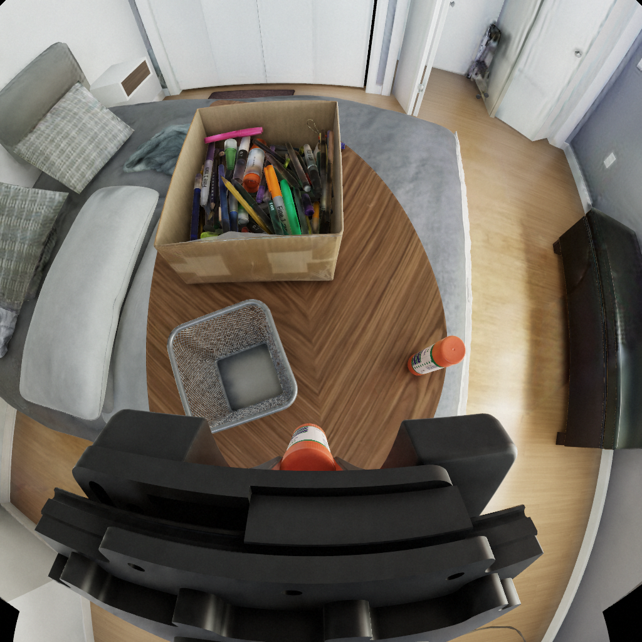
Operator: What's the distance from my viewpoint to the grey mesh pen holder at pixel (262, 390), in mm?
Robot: 351 mm
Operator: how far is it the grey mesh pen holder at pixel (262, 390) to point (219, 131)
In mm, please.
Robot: 378 mm
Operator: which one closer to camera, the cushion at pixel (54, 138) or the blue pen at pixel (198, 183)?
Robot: the blue pen
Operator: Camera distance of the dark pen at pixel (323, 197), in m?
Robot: 0.360 m
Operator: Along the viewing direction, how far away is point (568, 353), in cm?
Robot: 133.5 cm
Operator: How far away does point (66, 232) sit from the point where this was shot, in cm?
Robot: 96.7 cm
